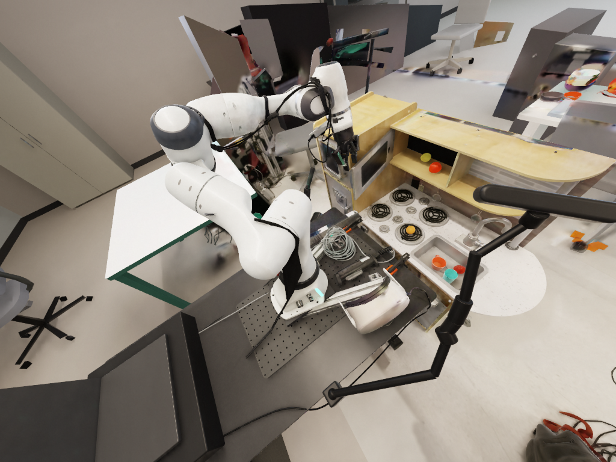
Q: Let me know how far beyond the headset seen at x=389, y=305 the microwave door seen at x=362, y=173 sits along the viewing direction. In cm, please. Return JSON.
A: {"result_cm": 29.5}
Q: Checking: how far is the coiled grey cable seen at x=330, y=232 from my camera right now (cm)? Return JSON.
A: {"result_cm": 89.4}
Q: How far is the backpack seen at x=557, y=445 from where the picture was taken (cm)? Return JSON.
A: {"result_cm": 72.5}
Q: Which of point x=136, y=399 and the faucet seen at x=507, y=228 is the camera farther from? Return JSON.
A: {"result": "faucet seen at x=507, y=228"}
Q: what's the real distance the microwave door seen at x=362, y=173 to the coiled grey cable seen at x=330, y=232
In cm, please. Return JSON.
A: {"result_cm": 28.4}
Q: Work out how far point x=521, y=389 is from the camera's viewpoint. In cm, please. Return JSON.
A: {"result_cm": 100.3}
Q: Need to know if point x=388, y=309 is further from the camera than point x=494, y=199. Return JSON.
A: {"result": true}
